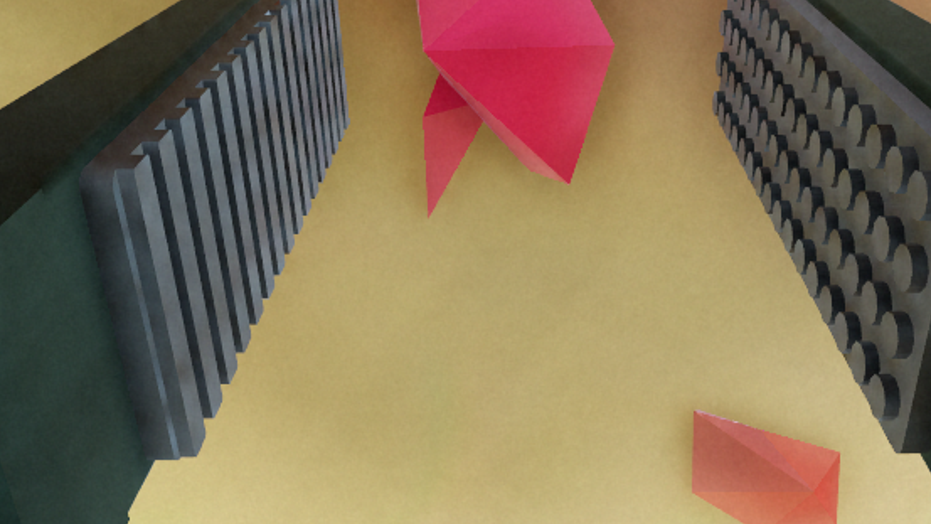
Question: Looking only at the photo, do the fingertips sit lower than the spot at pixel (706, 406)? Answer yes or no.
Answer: No.

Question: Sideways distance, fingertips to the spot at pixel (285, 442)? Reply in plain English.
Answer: The left/right displacement of the spot at pixel (285, 442) relative to the tool tip is 1.6 inches to the left.

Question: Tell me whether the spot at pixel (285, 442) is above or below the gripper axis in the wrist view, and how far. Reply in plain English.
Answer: On the wrist cam picture, the spot at pixel (285, 442) is away from where the fingers aim, vertically, by 2.9 inches down.

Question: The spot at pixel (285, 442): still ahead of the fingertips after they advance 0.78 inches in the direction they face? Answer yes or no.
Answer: No.

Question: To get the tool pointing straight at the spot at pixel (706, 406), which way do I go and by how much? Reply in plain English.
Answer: Aligning the claw with the spot at pixel (706, 406) in the gripper's frame takes 1.2 inches to the right and 2.7 inches down.

